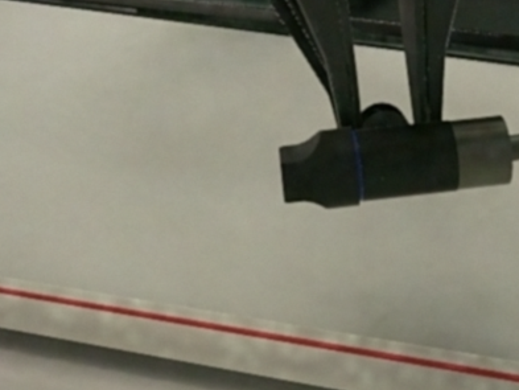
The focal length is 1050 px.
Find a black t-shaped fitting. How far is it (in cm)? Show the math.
Position in the image: (326, 183)
Edge pixels: (280, 167), (455, 141)
Size in pixels = √((455 - 280)² + (167 - 141)²) = 177 px
True size ≈ 5.8 cm
Depth = focal length · true size / size in pixels = 1050 · 5.8 / 177 = 34.4 cm
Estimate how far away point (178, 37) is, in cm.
71.9
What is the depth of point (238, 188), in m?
0.558
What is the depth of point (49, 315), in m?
0.458
